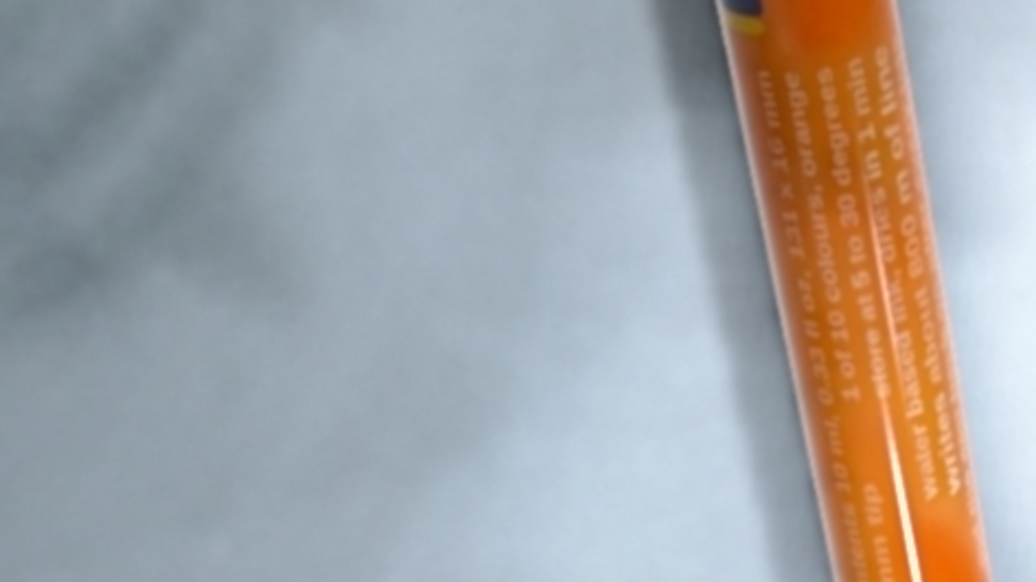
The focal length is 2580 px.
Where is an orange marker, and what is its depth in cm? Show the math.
Location: (853, 320)
Edges: (773, 271), (934, 239)
Span in pixels = √((934 − 773)² + (271 − 239)²) = 164 px
Physical span ≈ 1.6 cm
Depth = focal length × physical span / span in pixels = 2580 × 1.6 / 164 = 25.2 cm
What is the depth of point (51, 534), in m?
0.286
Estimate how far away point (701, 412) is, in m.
0.273
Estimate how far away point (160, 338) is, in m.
0.274
